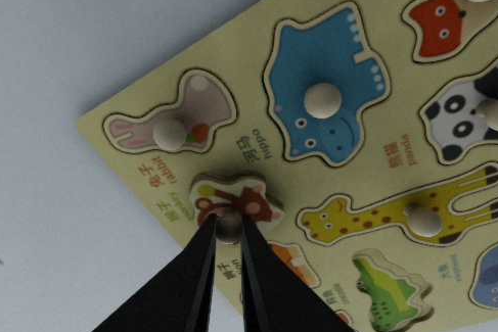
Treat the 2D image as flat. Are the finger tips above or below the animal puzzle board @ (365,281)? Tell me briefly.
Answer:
The finger tips appear above the animal puzzle board @ (365,281) in the 2D image.
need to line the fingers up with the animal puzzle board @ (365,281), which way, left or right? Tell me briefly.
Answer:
My answer: right.
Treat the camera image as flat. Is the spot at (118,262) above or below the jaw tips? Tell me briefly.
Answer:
In the camera image, the spot at (118,262) is below the jaw tips.
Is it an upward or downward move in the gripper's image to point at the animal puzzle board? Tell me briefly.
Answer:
Down.
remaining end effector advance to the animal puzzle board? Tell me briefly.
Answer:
Estimated 1.4 centimeters.
